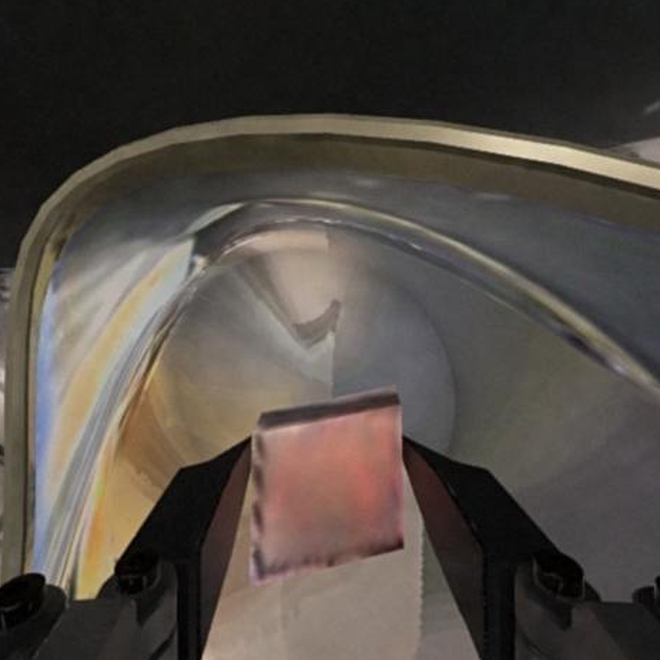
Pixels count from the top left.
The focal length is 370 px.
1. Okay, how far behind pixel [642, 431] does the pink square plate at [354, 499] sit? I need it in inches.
1.0
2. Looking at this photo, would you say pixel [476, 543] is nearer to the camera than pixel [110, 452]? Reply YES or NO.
YES.
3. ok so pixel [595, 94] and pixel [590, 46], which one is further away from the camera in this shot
pixel [595, 94]
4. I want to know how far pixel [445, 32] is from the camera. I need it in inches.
4.9
